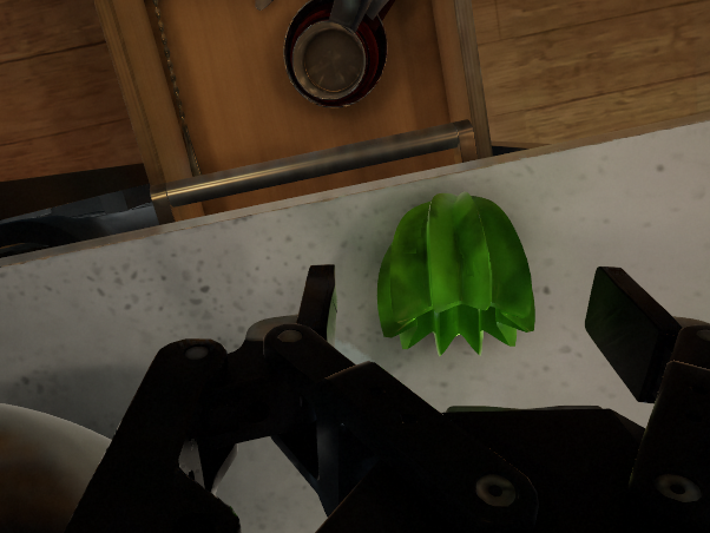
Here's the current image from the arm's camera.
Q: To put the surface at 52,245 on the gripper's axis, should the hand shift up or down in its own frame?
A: down
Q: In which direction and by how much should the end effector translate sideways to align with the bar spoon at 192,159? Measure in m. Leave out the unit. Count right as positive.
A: -0.180
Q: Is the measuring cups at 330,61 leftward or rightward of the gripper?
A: left
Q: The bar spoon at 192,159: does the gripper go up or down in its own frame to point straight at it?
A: down
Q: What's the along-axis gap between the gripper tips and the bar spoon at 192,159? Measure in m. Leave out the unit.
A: 0.354
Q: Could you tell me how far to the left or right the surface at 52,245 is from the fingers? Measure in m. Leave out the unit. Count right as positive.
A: -0.261
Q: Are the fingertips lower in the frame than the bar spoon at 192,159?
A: yes
